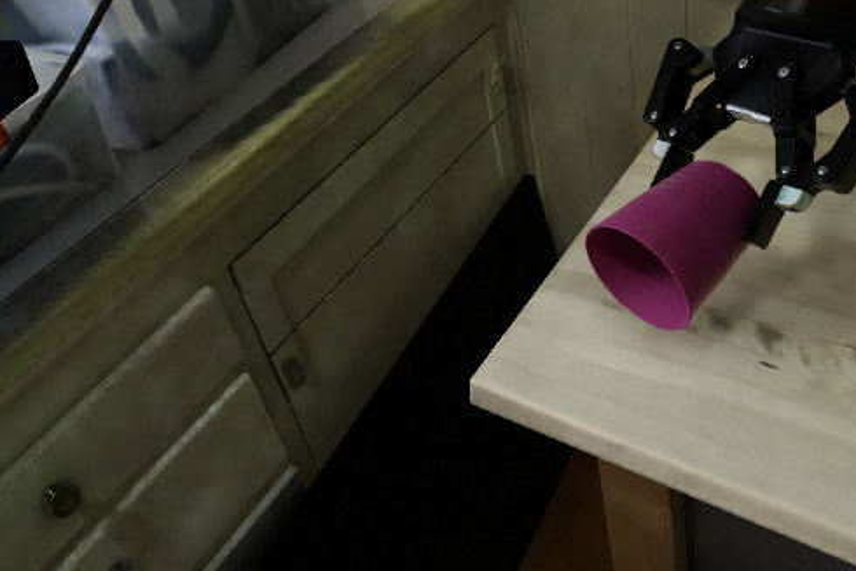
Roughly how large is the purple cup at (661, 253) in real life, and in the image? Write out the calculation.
Actual size ≈ 10.4 cm
Opposite edges: (616, 299), (740, 175)
Size in the image = √((740 - 616)² + (299 - 175)²) = 175 px
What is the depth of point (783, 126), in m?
0.46
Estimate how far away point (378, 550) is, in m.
1.05
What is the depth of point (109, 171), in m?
0.84
